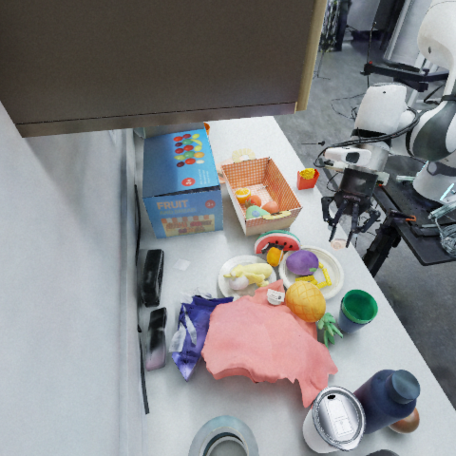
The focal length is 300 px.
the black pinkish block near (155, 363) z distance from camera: 0.635 m
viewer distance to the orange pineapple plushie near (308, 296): 0.687 m
